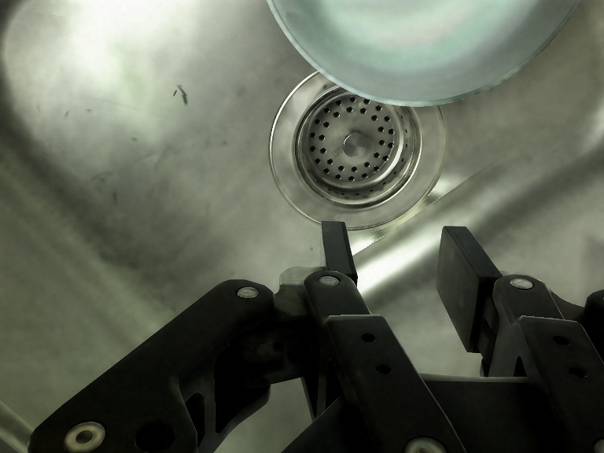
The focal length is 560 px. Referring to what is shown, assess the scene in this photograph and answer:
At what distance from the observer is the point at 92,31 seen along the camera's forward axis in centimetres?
33.3

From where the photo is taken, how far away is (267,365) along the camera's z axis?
123 mm

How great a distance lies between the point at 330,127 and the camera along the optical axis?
15.65 inches

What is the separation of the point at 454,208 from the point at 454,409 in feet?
1.03

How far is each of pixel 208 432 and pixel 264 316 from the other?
25mm

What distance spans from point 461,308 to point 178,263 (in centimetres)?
27.7

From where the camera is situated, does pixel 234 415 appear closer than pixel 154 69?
Yes

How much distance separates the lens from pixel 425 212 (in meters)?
0.39

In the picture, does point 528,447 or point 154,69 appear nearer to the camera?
point 528,447

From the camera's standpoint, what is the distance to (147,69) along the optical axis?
13.56 inches

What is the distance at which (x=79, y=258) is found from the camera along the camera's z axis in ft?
1.19

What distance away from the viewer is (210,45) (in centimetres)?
34.3

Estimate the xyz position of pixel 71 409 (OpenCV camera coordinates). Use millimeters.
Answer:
(-35, 27, 84)

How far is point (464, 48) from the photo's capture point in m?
0.33

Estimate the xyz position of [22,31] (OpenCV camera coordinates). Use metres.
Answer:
(-0.164, -0.115, 0.329)

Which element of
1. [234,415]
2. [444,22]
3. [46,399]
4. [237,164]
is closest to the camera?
[234,415]

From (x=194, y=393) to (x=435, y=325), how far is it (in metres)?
0.28
